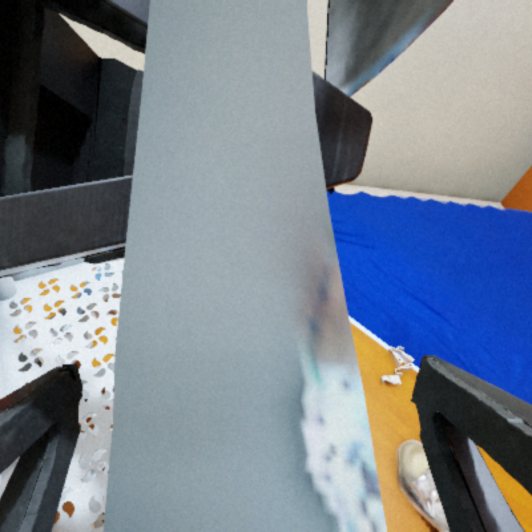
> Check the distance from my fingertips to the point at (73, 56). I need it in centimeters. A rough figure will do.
My estimate: 10 cm.
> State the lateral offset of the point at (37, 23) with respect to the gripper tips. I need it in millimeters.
36 mm left.
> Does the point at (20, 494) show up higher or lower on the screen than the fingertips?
The point at (20, 494) is lower in the image.
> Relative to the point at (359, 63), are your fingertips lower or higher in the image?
The fingertips are lower in the image.
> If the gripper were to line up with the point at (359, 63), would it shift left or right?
Right, judging by the image.
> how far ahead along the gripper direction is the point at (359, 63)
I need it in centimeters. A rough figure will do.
Close to 6 cm.
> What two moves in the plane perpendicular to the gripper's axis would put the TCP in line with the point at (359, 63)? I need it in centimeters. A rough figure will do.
You'd move 4 cm right and 7 cm up.
